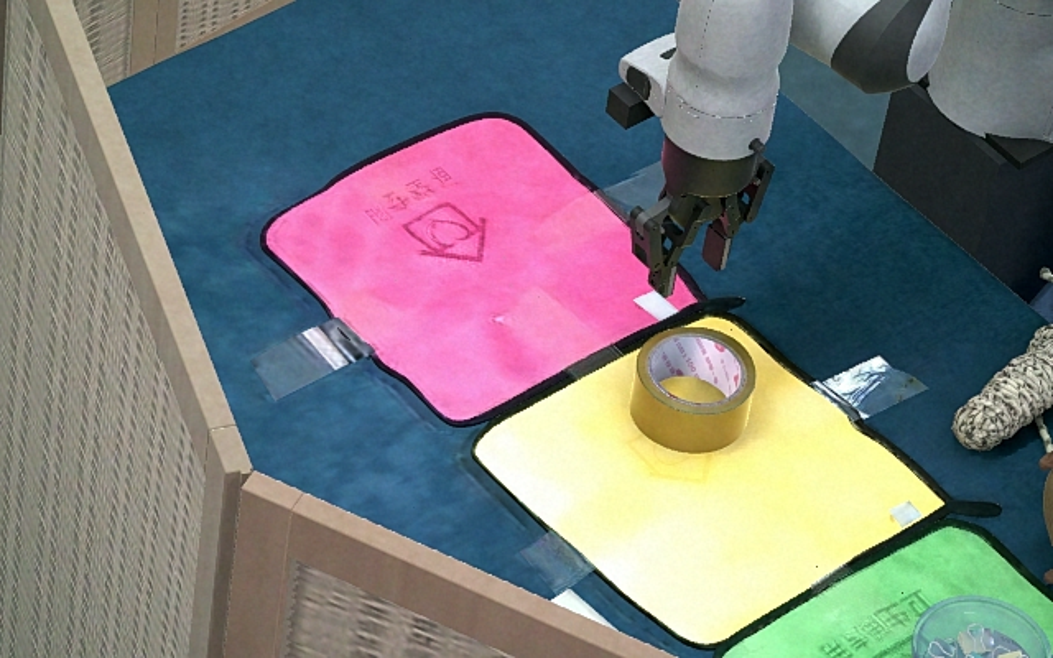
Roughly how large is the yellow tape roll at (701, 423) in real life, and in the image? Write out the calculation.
Physical span ≈ 11.1 cm
Opposite edges: (681, 452), (703, 327)
Apparent span = sqrt((703 - 681)^2 + (452 - 327)^2) = 127 px
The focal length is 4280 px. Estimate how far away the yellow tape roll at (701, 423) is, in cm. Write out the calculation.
Distance from the camera = focal length * physical span / apparent span = 4280 * 11.1 / 127 = 374.1 cm
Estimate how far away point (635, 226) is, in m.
3.407
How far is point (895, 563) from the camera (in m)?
3.497
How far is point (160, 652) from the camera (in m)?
2.448
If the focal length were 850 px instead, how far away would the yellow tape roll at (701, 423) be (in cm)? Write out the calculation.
Distance from the camera = focal length * physical span / apparent span = 850 * 11.1 / 127 = 74.3 cm
